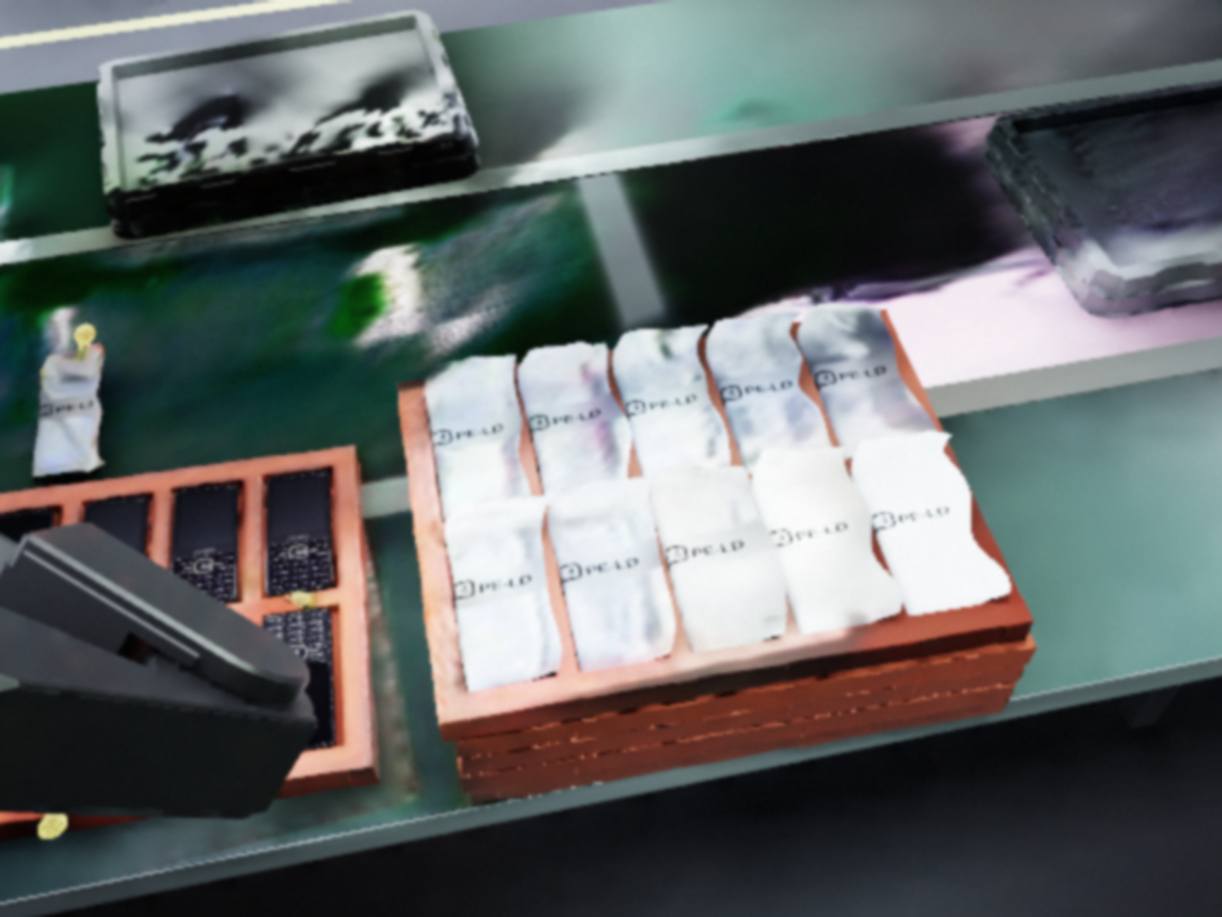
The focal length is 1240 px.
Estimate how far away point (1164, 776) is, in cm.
174.4
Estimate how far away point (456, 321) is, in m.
1.224
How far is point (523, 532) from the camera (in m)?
0.893
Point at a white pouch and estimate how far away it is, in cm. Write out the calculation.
Pixel: (508, 603)
Edges: (455, 596), (547, 590)
Apparent size = √((547 - 455)² + (596 - 590)²) = 92 px
Real size ≈ 6.5 cm
Distance from the camera = focal length · real size / apparent size = 1240 · 6.5 / 92 = 87.6 cm
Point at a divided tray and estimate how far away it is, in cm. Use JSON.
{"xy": [346, 770], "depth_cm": 90.8}
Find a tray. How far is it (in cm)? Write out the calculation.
Pixel: (222, 123)
Edges: (101, 144), (455, 80)
Apparent size = √((455 - 101)² + (144 - 80)²) = 360 px
Real size ≈ 39.0 cm
Distance from the camera = focal length · real size / apparent size = 1240 · 39.0 / 360 = 134.3 cm
